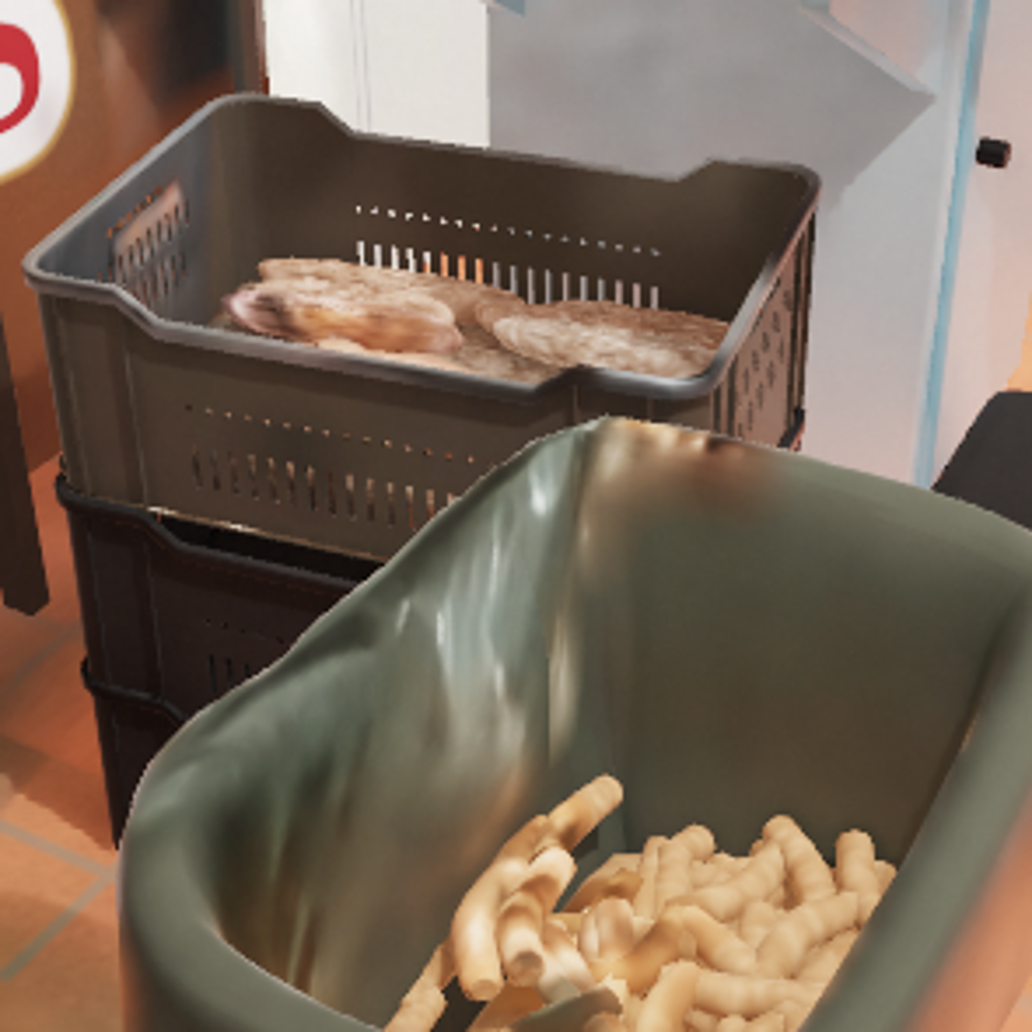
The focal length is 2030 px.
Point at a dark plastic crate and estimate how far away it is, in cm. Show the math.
Location: (110, 348)
Opposite edges: (35, 290), (803, 390)
Span in the image = √((803 - 35)² + (390 - 290)²) = 774 px
Physical span ≈ 66.9 cm
Depth = focal length × physical span / span in the image = 2030 × 66.9 / 774 = 175.5 cm
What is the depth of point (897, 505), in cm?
131.0
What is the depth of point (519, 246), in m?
1.942
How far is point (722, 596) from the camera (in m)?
1.381
